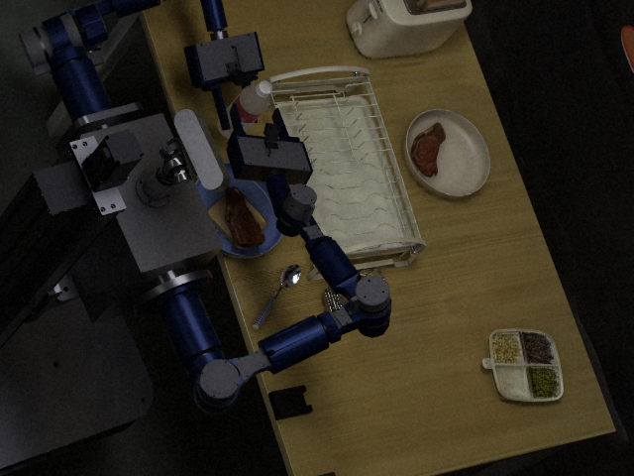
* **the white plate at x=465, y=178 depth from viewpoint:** 431 cm
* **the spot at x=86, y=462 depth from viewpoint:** 447 cm
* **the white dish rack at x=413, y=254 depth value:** 408 cm
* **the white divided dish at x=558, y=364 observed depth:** 420 cm
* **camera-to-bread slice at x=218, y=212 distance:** 398 cm
